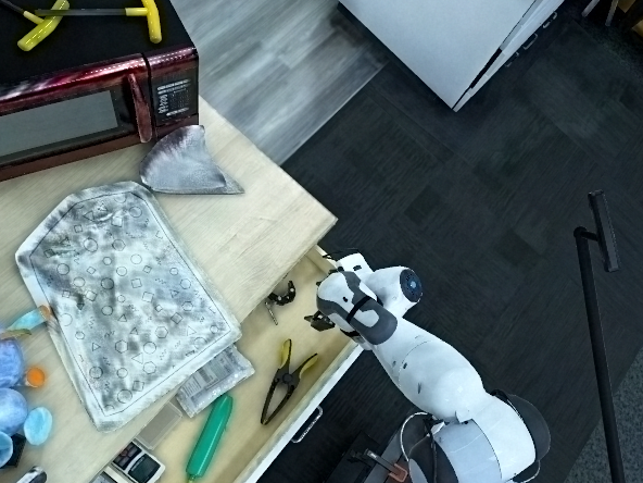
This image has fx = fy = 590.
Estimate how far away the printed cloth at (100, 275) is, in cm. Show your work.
Actual span ≈ 45.0 cm
Endpoints: (55, 209), (175, 386)
Span in the image = √((175 − 55)² + (386 − 209)²) = 214 px
Depth = focal length × actual span / span in the image = 590 × 45.0 / 214 = 124.1 cm
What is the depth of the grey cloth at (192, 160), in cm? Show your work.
Actual span ≈ 15.6 cm
Endpoints: (192, 125), (192, 194)
Span in the image = 194 − 125 = 69 px
Depth = focal length × actual span / span in the image = 590 × 15.6 / 69 = 133.4 cm
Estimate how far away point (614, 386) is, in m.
2.588
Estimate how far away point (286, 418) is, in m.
1.450
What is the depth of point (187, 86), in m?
1.229
